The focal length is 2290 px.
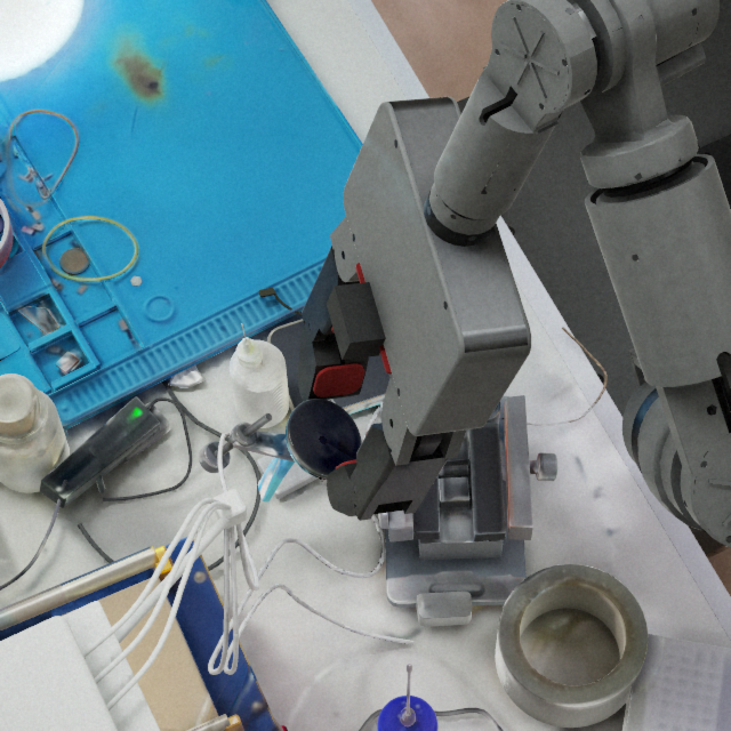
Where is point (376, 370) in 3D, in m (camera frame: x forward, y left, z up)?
(1.732, -0.008, -0.004)

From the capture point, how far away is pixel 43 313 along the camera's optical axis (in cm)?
175.0

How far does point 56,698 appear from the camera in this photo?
1148mm

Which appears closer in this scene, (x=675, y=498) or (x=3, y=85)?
(x=675, y=498)

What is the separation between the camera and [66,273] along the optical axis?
1.769m

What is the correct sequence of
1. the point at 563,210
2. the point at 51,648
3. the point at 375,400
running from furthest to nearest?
the point at 563,210 > the point at 375,400 > the point at 51,648

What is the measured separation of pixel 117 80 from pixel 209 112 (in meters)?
0.081

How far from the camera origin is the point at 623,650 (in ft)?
5.315

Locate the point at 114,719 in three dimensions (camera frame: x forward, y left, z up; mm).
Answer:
(1177, 129, -182)

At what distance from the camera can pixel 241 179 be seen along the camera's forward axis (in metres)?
1.809

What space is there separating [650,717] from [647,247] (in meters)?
0.494

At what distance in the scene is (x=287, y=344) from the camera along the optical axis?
1.744m

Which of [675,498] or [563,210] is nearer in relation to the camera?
[675,498]

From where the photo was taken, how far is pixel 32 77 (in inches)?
72.84

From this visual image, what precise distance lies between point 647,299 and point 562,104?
11.6cm

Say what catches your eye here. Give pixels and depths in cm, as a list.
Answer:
- white cable [225, 641]: 139.0 cm
- tape roll [529, 593]: 161.3 cm
- black electronic box [121, 436]: 170.0 cm

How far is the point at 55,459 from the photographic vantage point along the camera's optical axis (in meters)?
1.679

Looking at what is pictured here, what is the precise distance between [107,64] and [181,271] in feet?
0.663
